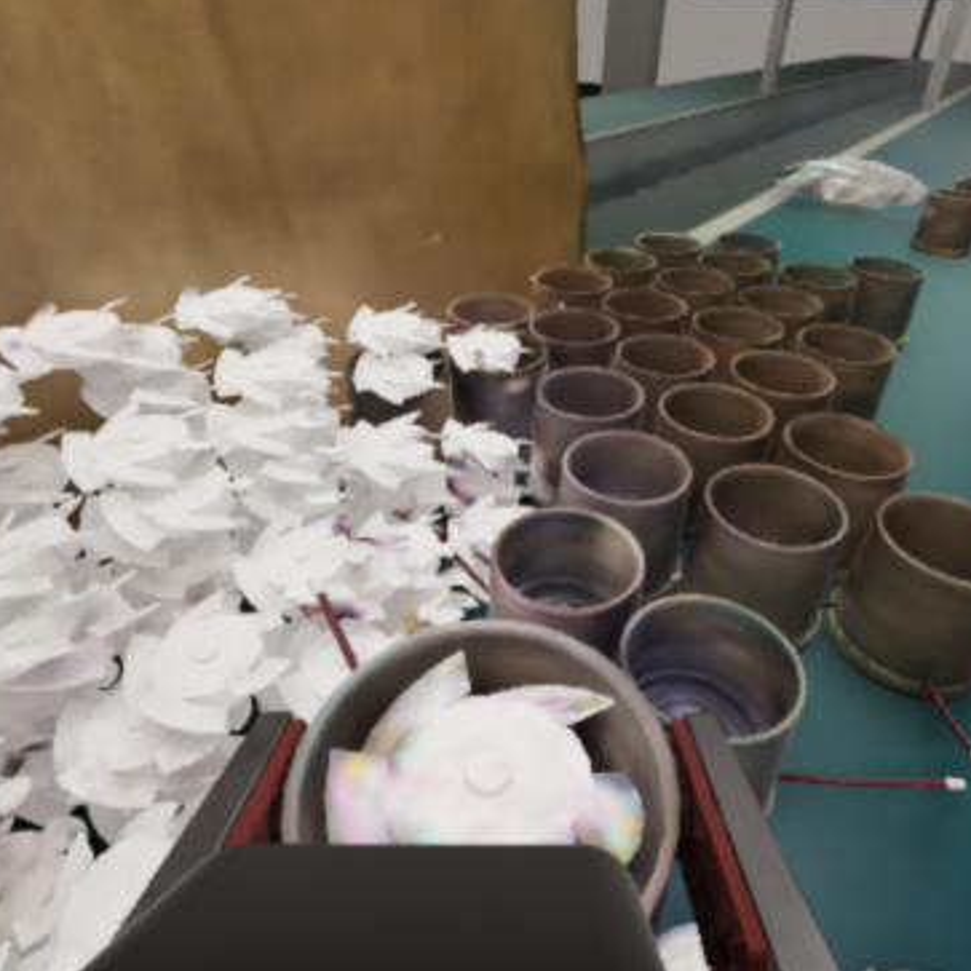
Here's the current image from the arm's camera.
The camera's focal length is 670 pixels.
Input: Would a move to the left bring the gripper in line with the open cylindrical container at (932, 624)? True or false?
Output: false
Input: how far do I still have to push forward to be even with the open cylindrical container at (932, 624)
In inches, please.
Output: That'd be 5.3in.
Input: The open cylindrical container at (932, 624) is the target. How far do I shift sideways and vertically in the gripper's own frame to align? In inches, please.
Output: Move the gripper 6.3in to the right and 1.9in down.
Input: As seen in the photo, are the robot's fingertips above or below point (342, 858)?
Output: The robot's fingertips appear above point (342, 858) in the photo.
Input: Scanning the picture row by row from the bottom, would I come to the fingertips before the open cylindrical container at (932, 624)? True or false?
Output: True.
